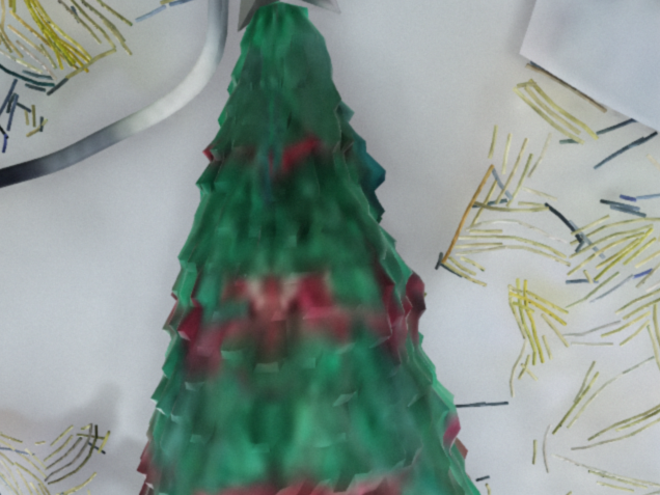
Question: Compare the depth of the spot at pixel (353,345) and the spot at pixel (54,161); which is closer to the camera?
a. the spot at pixel (54,161)
b. the spot at pixel (353,345)
Answer: b. the spot at pixel (353,345)

Question: Compare the depth of the cord seen at (218,22) and the spot at pixel (351,430); which is closer to the camera?
a. the spot at pixel (351,430)
b. the cord seen at (218,22)
Answer: a. the spot at pixel (351,430)

Question: Compare the depth of the spot at pixel (637,309) and the spot at pixel (310,64); which is closer to the camera?
a. the spot at pixel (637,309)
b. the spot at pixel (310,64)
Answer: b. the spot at pixel (310,64)

